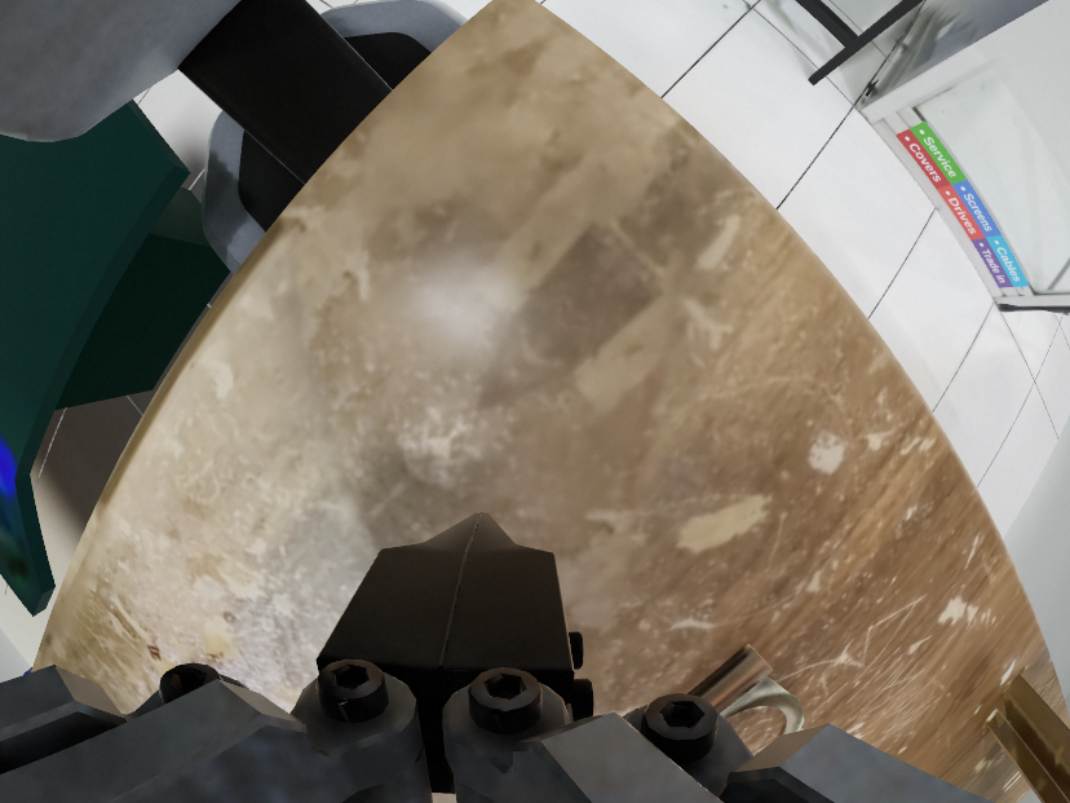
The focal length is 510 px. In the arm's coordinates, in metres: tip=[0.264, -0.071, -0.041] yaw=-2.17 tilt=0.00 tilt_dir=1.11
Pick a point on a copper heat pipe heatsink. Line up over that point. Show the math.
Copper heat pipe heatsink: pixel (728, 697)
Where the gripper would land: (489, 489)
Offset right in the picture ≈ 0.072 m
Offset up in the picture ≈ -0.072 m
Picture right, in the arm's axes = (cos(yaw), sin(yaw)) = (cos(-2.17), sin(-2.17)) = (-0.564, -0.826)
Picture up, in the arm's axes = (-sin(yaw), cos(yaw)) = (0.826, -0.564)
Move = offset right × picture right + offset up × picture up = 0.072 × (-0.564, -0.826) + (-0.072) × (0.826, -0.564) = (-0.100, -0.019) m
New position = tip + move = (0.264, -0.071) + (-0.100, -0.019) = (0.164, -0.090) m
Length of the move = √((-0.100)² + (-0.019)²) = 0.102 m
Already lined up (within 0.02 m)? 0.102 ≥ 0.02, so no
